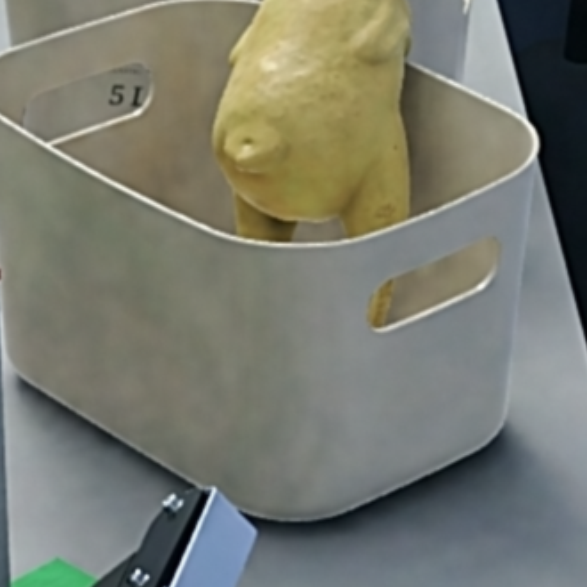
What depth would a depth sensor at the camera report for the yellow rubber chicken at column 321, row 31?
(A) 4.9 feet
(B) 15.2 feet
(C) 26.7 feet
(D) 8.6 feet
A
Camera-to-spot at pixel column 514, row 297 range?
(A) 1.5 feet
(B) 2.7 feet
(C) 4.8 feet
C
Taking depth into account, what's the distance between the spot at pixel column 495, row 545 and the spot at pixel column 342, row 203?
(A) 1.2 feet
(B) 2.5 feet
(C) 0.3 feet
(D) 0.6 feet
D
